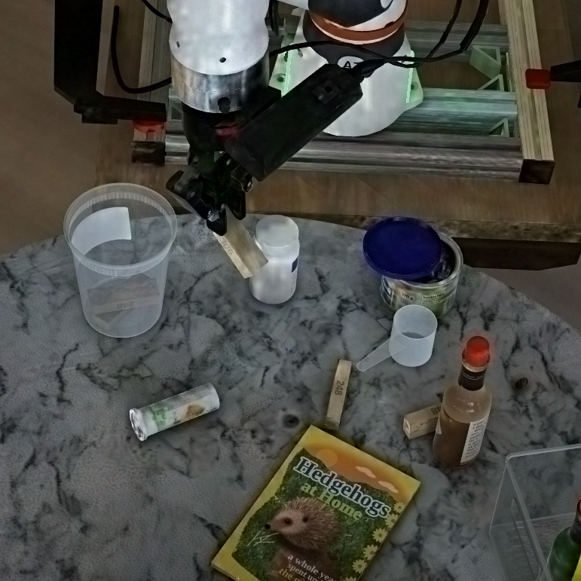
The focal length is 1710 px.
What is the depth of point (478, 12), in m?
1.615
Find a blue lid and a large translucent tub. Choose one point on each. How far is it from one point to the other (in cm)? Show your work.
Blue lid: pixel (412, 254), depth: about 184.7 cm
Large translucent tub: pixel (114, 254), depth: about 185.4 cm
Difference in the image plane: about 32.3 cm
Depth difference = 185.4 - 184.7 = 0.7 cm
Total distance = sqrt(difference in the image plane^2 + depth difference^2) = sqrt(32.3^2 + 0.7^2) = 32.3 cm
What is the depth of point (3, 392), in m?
1.769
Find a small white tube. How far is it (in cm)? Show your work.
Pixel: (167, 418)
Edges: (155, 417), (217, 394)
Apparent size = sqrt((217 - 155)^2 + (417 - 394)^2) = 66 px
Real size: about 7.0 cm
Distance = focal length * real size / apparent size = 1710 * 7.0 / 66 = 181.4 cm
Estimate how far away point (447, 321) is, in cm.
187.0
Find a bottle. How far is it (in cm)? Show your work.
Pixel: (471, 387)
Edges: (442, 403), (488, 415)
Apparent size = sqrt((488 - 442)^2 + (415 - 403)^2) = 48 px
Real size: about 4.7 cm
Distance = focal length * real size / apparent size = 1710 * 4.7 / 48 = 167.4 cm
